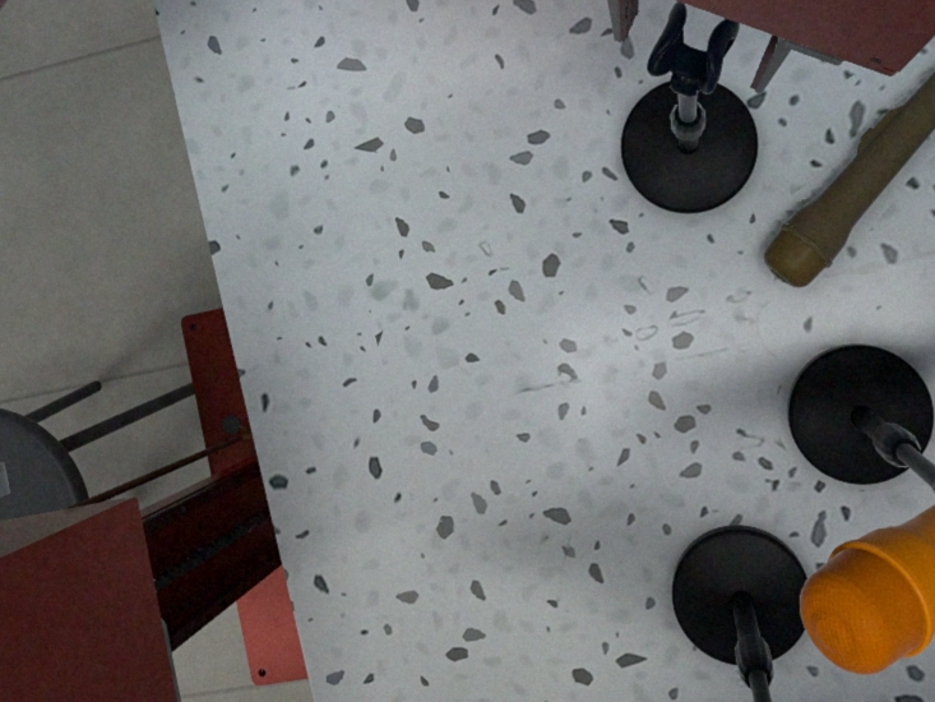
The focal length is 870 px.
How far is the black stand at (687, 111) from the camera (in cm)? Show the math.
Actual span ≈ 9.9 cm
Opposite edges: (643, 95), (757, 136)
Apparent span = √((757 - 643)² + (136 - 95)²) = 121 px
Distance = focal length · actual span / apparent span = 870 · 9.9 / 121 = 71.2 cm
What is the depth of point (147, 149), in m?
1.61
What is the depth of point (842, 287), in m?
0.72
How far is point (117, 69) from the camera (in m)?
1.62
